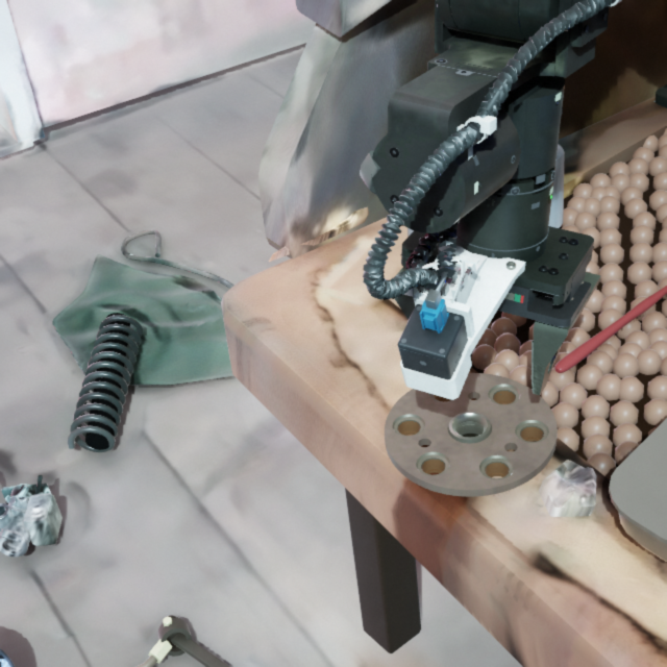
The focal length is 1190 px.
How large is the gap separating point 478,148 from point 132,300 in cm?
116.2

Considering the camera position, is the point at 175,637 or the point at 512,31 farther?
the point at 175,637

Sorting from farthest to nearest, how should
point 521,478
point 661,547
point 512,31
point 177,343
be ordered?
point 177,343 > point 521,478 > point 661,547 > point 512,31

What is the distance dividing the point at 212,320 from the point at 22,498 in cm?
41.3

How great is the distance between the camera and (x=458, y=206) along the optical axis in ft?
1.962

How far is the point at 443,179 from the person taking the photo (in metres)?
0.595

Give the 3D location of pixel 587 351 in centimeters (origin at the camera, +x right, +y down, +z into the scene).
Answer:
(18.5, 1.3, 86.9)

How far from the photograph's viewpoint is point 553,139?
2.171 feet

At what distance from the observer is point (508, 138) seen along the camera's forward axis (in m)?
0.619

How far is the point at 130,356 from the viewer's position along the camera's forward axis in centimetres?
155.9

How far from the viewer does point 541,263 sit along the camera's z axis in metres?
0.697

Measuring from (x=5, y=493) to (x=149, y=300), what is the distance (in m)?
0.401

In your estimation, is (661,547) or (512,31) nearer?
(512,31)

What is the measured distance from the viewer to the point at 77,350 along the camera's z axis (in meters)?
1.628

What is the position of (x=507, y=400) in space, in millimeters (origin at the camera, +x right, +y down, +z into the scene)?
(122, 47, 843)

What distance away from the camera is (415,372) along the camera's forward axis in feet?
2.163

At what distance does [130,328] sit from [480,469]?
0.881 metres
